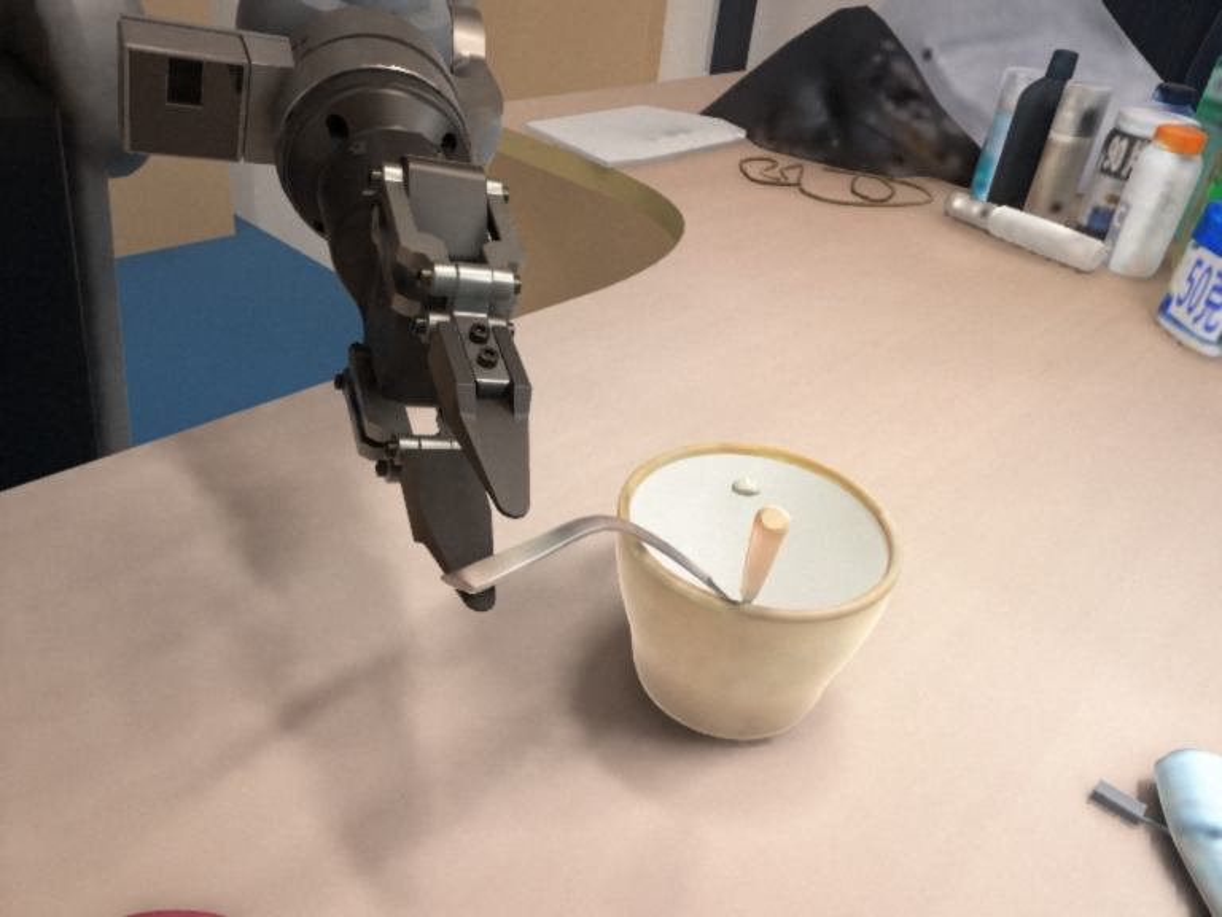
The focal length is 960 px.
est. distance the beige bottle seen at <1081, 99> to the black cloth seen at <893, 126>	7.6 in
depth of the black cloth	36.4 in
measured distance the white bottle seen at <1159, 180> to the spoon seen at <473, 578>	27.3 in
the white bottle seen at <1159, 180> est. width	1.8 in
